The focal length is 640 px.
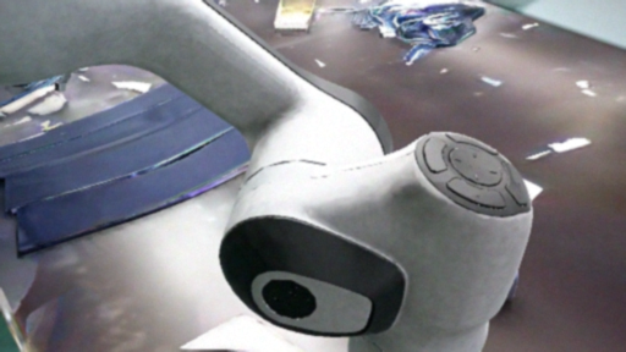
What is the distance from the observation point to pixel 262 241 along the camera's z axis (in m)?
0.35

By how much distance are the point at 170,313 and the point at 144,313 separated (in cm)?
3.8

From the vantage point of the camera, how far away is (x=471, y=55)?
1.70 m

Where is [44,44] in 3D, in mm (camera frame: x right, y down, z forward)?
(-132, -65, 316)

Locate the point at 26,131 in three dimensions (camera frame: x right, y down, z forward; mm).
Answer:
(-607, -95, 1359)

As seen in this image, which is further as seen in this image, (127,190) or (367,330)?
(127,190)

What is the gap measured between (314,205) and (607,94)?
54.19 inches

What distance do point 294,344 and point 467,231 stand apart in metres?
0.61

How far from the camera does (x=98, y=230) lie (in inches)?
42.98

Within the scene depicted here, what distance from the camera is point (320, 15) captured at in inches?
75.57

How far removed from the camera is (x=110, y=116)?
1.38m

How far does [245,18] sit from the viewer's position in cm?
188.9

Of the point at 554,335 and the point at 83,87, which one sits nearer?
the point at 554,335

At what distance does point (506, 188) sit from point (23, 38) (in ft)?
0.84

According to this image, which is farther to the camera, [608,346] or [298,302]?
[608,346]

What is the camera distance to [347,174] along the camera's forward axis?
1.202ft

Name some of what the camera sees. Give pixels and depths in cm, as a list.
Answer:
- white paper scrap (250, 335): 90.5 cm

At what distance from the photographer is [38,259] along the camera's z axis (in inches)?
40.79
